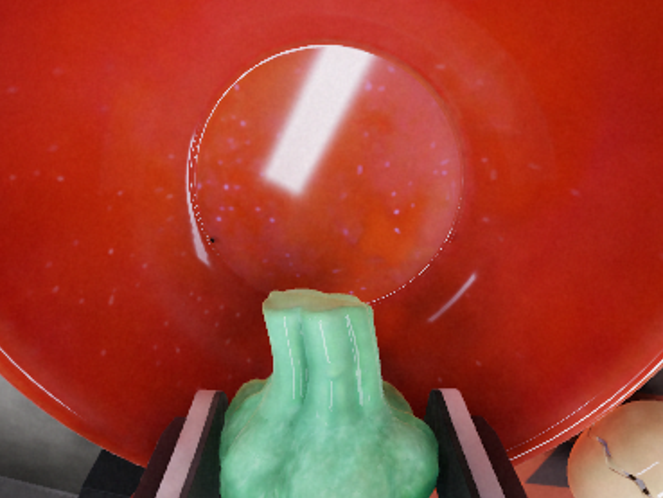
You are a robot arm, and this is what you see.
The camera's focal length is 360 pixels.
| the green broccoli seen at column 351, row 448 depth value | 2.8 inches |
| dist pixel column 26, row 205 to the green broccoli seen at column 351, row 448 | 3.6 inches |
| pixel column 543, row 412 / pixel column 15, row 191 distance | 5.7 inches |
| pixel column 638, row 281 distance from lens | 3.5 inches |
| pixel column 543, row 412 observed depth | 3.9 inches |
